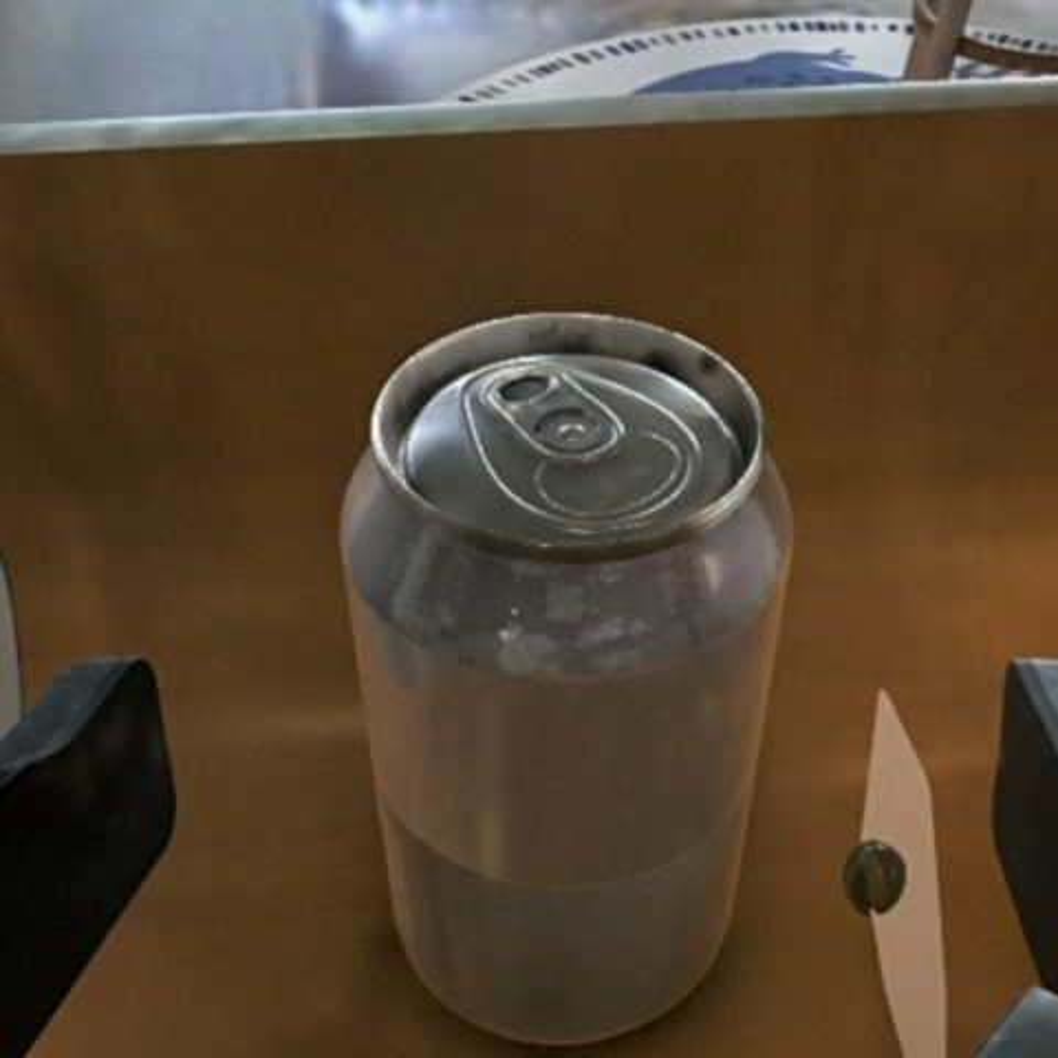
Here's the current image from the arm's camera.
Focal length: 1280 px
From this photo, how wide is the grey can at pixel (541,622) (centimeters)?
The width of the grey can at pixel (541,622) is 6.1 centimeters.

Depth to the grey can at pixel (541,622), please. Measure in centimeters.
Seen from the camera, the grey can at pixel (541,622) lies at a depth of 16.2 centimeters.

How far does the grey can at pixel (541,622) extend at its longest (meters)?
Lengthwise, the grey can at pixel (541,622) comes in at around 0.124 meters.

